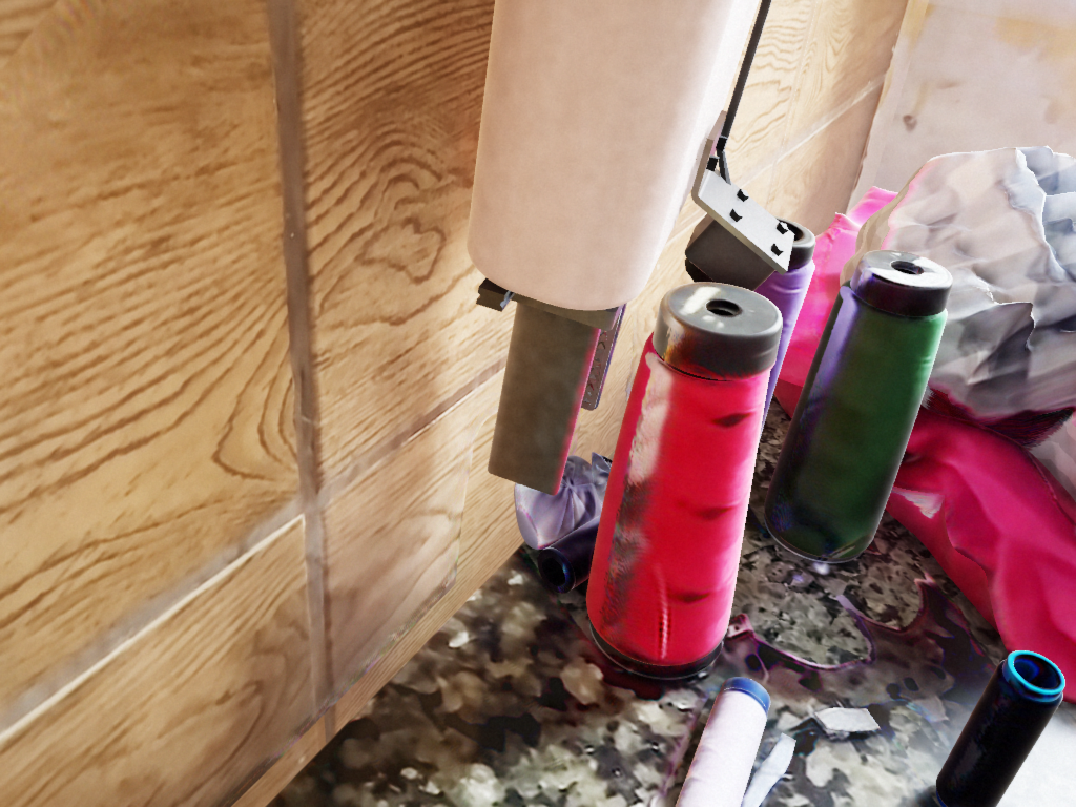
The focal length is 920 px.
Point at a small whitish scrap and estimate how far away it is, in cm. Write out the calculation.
Position in the image: (862, 720)
Opposite edges: (819, 719), (873, 719)
Apparent size = 873 - 819 = 54 px
Actual size ≈ 1.8 cm
Depth = focal length · actual size / apparent size = 920 · 1.8 / 54 = 30.7 cm
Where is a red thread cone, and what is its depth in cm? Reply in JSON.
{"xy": [701, 347], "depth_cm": 24.3}
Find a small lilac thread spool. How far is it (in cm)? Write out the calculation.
Position in the image: (728, 728)
Opposite edges: (700, 738), (754, 758)
Apparent size = √((754 - 700)² + (758 - 738)²) = 58 px
Actual size ≈ 1.6 cm
Depth = focal length · actual size / apparent size = 920 · 1.6 / 58 = 25.4 cm
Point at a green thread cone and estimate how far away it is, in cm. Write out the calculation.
Position in the image: (863, 380)
Opposite edges: (807, 558), (908, 253)
Apparent size = √((908 - 807)² + (558 - 253)²) = 321 px
Actual size ≈ 12.1 cm
Depth = focal length · actual size / apparent size = 920 · 12.1 / 321 = 34.7 cm
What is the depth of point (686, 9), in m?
0.184
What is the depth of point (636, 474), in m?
0.271
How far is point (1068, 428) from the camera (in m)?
0.322
